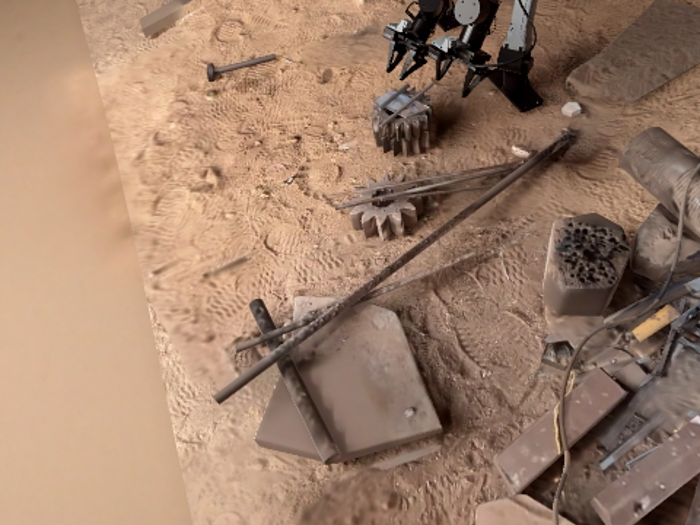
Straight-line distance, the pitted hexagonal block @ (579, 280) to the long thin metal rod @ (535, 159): 47 cm.
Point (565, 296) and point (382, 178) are 58 cm apart.
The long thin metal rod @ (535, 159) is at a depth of 155 cm.
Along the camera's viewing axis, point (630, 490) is 96 cm out.
